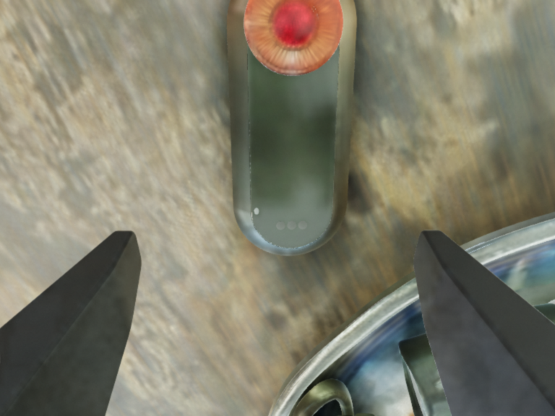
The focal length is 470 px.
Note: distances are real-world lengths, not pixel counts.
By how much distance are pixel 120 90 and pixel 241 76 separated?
0.160ft

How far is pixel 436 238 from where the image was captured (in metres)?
0.098

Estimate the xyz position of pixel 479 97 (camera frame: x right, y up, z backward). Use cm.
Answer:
(7.3, 4.0, -17.0)

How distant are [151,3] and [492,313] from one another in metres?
0.137

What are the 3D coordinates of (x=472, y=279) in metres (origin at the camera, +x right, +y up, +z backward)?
(0.035, -0.013, -0.085)

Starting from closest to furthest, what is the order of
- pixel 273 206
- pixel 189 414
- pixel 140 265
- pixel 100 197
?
pixel 140 265 → pixel 273 206 → pixel 100 197 → pixel 189 414

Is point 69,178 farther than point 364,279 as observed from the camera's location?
No

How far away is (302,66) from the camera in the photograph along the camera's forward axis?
0.139 meters

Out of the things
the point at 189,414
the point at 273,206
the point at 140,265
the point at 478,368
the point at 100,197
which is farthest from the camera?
the point at 189,414

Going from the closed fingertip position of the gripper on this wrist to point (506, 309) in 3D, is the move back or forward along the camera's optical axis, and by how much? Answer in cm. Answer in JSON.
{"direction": "back", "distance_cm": 2.8}

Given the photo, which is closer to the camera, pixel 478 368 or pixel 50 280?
pixel 478 368

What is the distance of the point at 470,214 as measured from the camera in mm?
186

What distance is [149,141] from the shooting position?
0.169m

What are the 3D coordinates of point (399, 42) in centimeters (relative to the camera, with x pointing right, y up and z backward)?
(4.2, 5.7, -16.2)

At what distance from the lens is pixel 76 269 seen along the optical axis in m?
0.087

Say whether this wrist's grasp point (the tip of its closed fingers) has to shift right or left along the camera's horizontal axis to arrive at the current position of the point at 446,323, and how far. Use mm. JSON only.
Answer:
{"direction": "right", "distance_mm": 32}

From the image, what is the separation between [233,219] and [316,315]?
0.183ft

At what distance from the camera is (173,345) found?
200 mm

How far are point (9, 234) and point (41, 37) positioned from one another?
75 mm

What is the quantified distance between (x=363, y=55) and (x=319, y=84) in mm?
31

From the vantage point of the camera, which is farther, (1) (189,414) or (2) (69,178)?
(1) (189,414)

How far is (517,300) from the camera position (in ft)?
0.262

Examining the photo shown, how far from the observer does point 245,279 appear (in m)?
0.191

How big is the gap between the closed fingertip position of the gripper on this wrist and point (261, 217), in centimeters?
5.0

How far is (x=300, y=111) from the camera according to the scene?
14.4cm

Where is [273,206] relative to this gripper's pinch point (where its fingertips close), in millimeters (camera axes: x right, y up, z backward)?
(-1, 10, -48)

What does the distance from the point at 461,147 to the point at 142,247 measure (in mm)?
128
